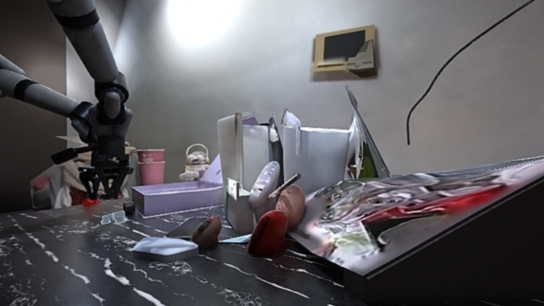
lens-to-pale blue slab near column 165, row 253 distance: 14.4 in
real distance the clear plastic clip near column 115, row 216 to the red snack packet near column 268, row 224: 17.5 in
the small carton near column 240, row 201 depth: 19.2 in
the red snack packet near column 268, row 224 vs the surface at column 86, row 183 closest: the red snack packet near column 268, row 224
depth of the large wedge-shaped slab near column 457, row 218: 10.1 in
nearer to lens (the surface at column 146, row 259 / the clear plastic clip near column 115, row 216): the surface at column 146, row 259
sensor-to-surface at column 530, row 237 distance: 9.8 in
